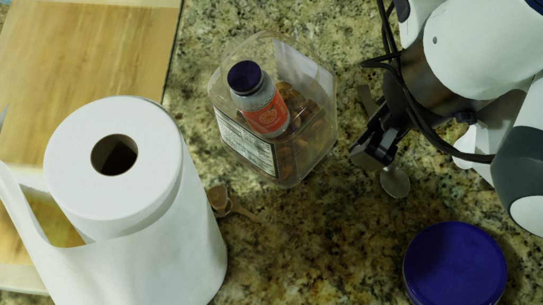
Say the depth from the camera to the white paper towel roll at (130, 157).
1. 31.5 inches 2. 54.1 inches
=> 1
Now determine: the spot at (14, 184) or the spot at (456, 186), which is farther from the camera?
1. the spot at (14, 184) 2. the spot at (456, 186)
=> 2
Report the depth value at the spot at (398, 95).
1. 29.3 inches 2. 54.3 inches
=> 1
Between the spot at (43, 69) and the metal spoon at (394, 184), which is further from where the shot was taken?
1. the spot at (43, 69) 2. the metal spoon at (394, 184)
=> 1
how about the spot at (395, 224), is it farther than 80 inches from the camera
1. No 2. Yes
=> 1
